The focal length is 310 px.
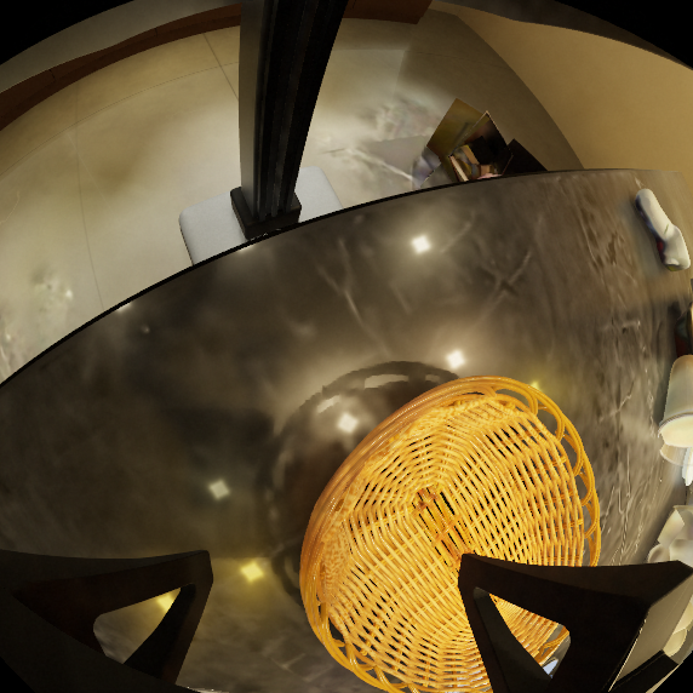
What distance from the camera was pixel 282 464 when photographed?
0.132m

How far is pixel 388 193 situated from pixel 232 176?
60.8cm

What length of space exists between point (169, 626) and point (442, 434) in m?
0.142

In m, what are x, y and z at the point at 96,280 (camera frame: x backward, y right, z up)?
(-0.831, -0.864, 0.238)

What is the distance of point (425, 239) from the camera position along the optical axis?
0.163 metres

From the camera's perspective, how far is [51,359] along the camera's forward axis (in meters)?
0.106

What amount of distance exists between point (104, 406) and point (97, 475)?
3.5 centimetres

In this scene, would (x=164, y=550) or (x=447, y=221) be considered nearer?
(x=164, y=550)

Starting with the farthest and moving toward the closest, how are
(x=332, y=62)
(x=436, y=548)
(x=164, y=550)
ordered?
(x=332, y=62) > (x=436, y=548) > (x=164, y=550)

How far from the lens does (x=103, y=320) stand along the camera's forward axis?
0.116 meters

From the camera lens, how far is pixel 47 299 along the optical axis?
2.513 feet

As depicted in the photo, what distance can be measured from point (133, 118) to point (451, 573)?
1.688 metres

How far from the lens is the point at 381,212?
15.8 centimetres

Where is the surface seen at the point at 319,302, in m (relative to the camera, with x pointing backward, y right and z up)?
(-0.144, -0.013, 0.020)

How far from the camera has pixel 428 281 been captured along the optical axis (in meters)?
0.161

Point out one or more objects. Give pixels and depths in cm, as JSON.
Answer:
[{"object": "orange woven basket", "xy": [487, 408], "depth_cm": 12.4}]

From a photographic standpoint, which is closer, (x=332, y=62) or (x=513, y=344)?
(x=513, y=344)

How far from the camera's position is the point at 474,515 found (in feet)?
0.486
